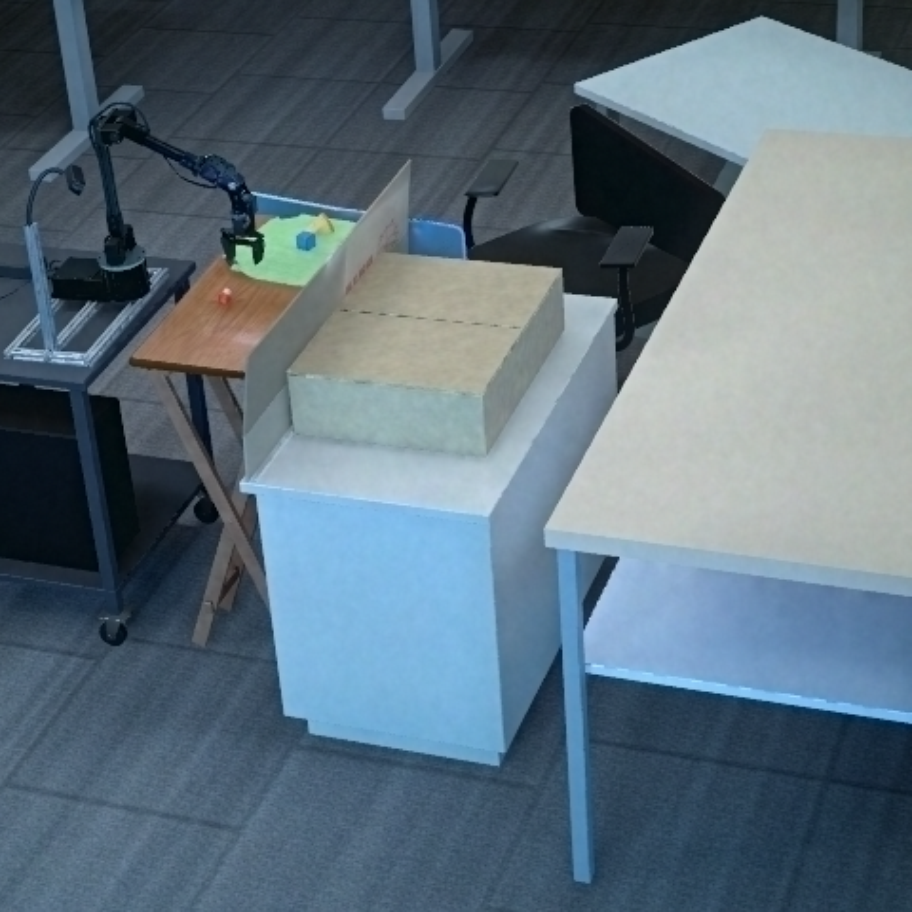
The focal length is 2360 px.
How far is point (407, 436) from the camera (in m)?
4.34
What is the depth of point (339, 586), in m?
4.36
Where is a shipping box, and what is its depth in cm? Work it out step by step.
Pixel: (460, 323)
Opposite edges: (311, 339), (541, 365)
Apparent size = √((541 − 311)² + (365 − 339)²) = 231 px
Real size ≈ 44.5 cm
Distance from the camera = focal length × real size / apparent size = 2360 × 44.5 / 231 = 454.6 cm
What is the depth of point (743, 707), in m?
4.55
